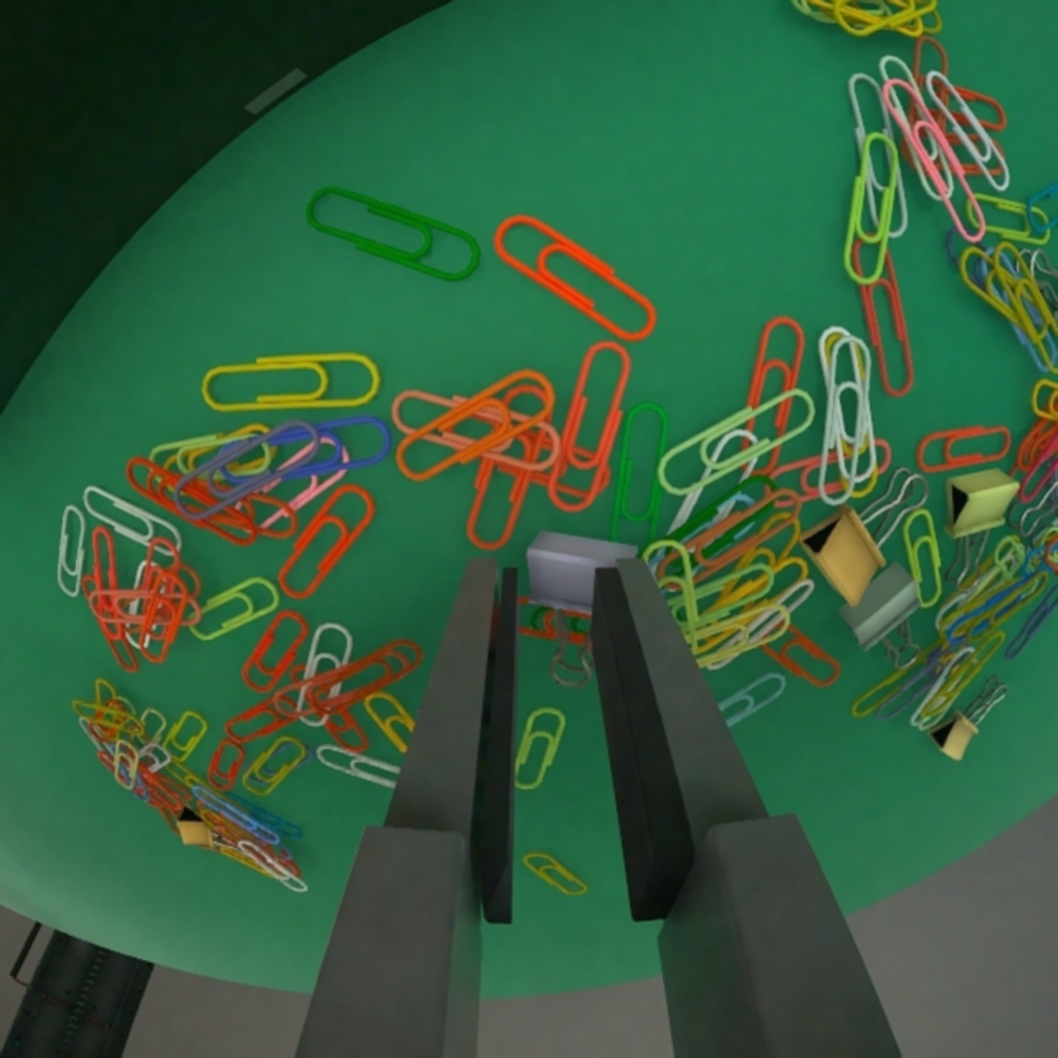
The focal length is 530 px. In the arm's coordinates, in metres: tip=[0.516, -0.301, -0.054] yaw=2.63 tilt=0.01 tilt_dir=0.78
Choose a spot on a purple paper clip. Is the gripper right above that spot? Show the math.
Purple paper clip: at (248, 486)
Going straight down, the gripper lands at: (553, 570)
Gap right in the image ≈ -0.050 m
Gap up in the image ≈ 0.014 m
Image right, in the arm's axes = (cos(yaw), sin(yaw)) = (cos(2.63), sin(2.63)) = (-0.872, 0.490)
Image up, in the arm's axes = (-sin(yaw), cos(yaw)) = (-0.490, -0.872)
Move = gap right × image right + gap up × image up = -0.050 × (-0.872, 0.490) + 0.014 × (-0.490, -0.872) = (0.037, -0.037) m
New position = tip + move = (0.516, -0.301) + (0.037, -0.037) = (0.553, -0.338) m
Distance to move = √(0.037² + (-0.037)²) = 0.052 m
Lined up (within 0.02 m)? 0.052 ≥ 0.02, so no
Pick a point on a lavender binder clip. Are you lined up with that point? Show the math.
Lavender binder clip: at (571, 589)
Going straight down, the gripper lands at: (553, 570)
Gap right in the image ≈ 0.003 m
Gap up in the image ≈ -0.004 m
Image right, in the arm's axes = (cos(yaw), sin(yaw)) = (cos(2.63), sin(2.63)) = (-0.872, 0.490)
Image up, in the arm's axes = (-sin(yaw), cos(yaw)) = (-0.490, -0.872)
Move = gap right × image right + gap up × image up = 0.003 × (-0.872, 0.490) + (-0.004) × (-0.490, -0.872) = (-0.001, 0.005) m
New position = tip + move = (0.516, -0.301) + (-0.001, 0.005) = (0.515, -0.296) m
Distance to move = √((-0.001)² + 0.005²) = 0.005 m
Lined up (within 0.02 m)? 0.005 < 0.02, so yes
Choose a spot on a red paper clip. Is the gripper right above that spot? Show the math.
Red paper clip: at (311, 531)
Going straight down, the gripper lands at: (553, 570)
Gap right in the image ≈ -0.042 m
Gap up in the image ≈ 0.004 m
Image right, in the arm's axes = (cos(yaw), sin(yaw)) = (cos(2.63), sin(2.63)) = (-0.872, 0.490)
Image up, in the arm's axes = (-sin(yaw), cos(yaw)) = (-0.490, -0.872)
Move = gap right × image right + gap up × image up = -0.042 × (-0.872, 0.490) + 0.004 × (-0.490, -0.872) = (0.035, -0.024) m
New position = tip + move = (0.516, -0.301) + (0.035, -0.024) = (0.551, -0.325) m
Distance to move = √(0.035² + (-0.024)²) = 0.042 m
Lined up (within 0.02 m)? 0.042 ≥ 0.02, so no
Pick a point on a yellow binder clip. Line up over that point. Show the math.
Yellow binder clip: at (976, 496)
Going straight down, the gripper lands at: (553, 570)
Gap right in the image ≈ 0.083 m
Gap up in the image ≈ 0.015 m
Image right, in the arm's axes = (cos(yaw), sin(yaw)) = (cos(2.63), sin(2.63)) = (-0.872, 0.490)
Image up, in the arm's axes = (-sin(yaw), cos(yaw)) = (-0.490, -0.872)
Move = gap right × image right + gap up × image up = 0.083 × (-0.872, 0.490) + 0.015 × (-0.490, -0.872) = (-0.080, 0.028) m
New position = tip + move = (0.516, -0.301) + (-0.080, 0.028) = (0.436, -0.273) m
Distance to move = √((-0.080)² + 0.028²) = 0.085 m
Lined up before the move (within 0.02 m)? 0.085 ≥ 0.02, so no
